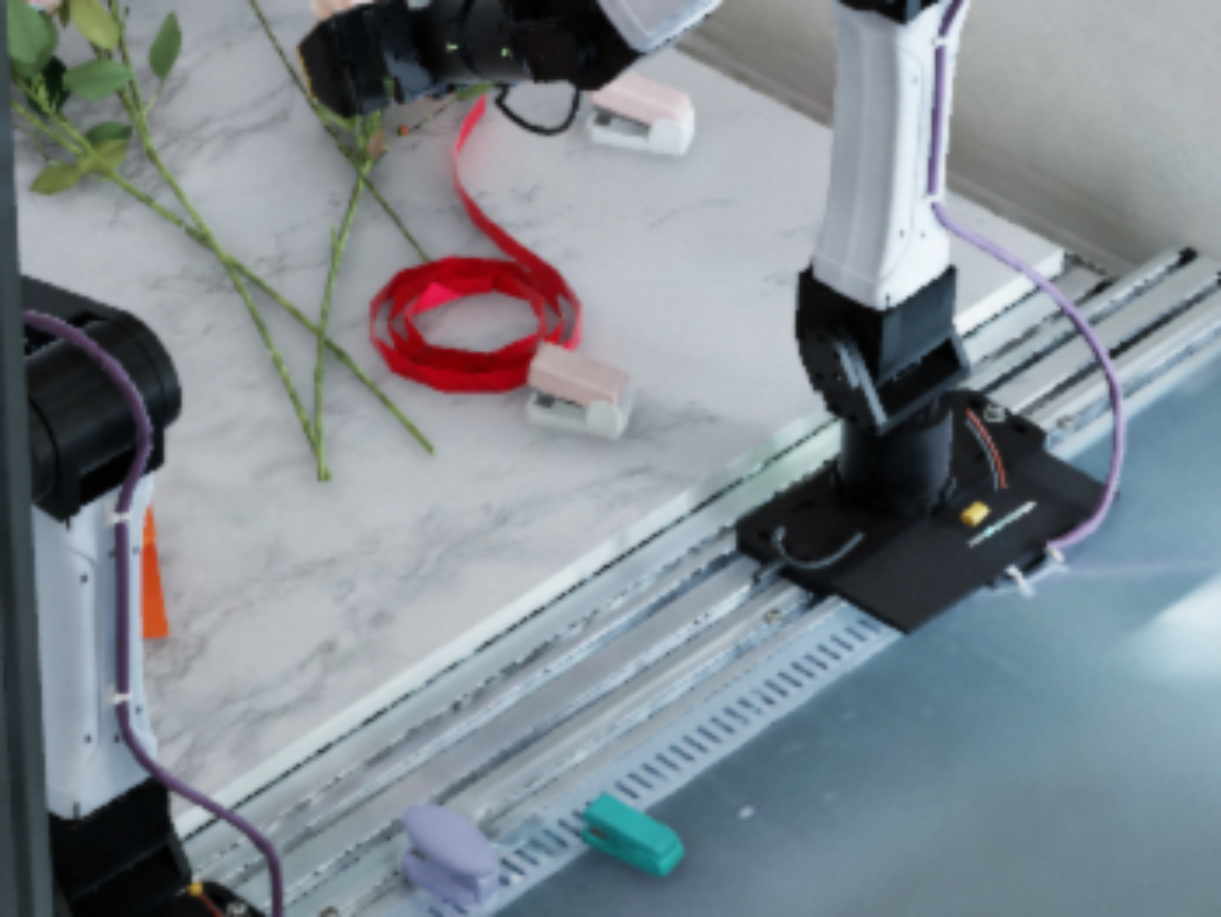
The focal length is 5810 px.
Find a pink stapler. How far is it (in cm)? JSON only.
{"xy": [573, 399], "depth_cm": 336.1}
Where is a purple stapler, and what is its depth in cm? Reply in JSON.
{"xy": [437, 855], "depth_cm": 303.4}
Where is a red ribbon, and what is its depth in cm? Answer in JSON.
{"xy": [483, 378], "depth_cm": 339.8}
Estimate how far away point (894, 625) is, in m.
3.224
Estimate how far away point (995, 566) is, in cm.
326.3
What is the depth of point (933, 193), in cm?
318.9
